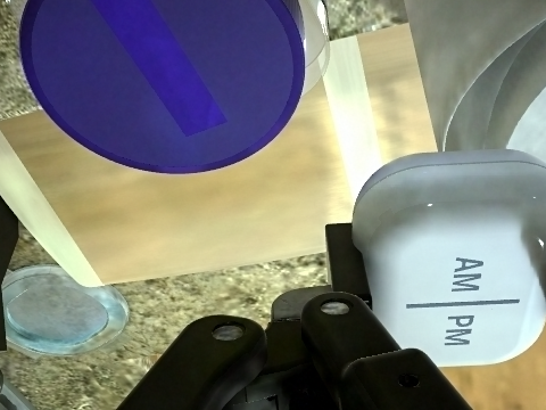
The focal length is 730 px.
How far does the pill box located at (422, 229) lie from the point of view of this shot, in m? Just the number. 0.140
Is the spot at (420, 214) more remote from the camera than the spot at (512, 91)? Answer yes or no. No.
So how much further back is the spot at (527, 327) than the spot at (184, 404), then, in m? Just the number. 0.058
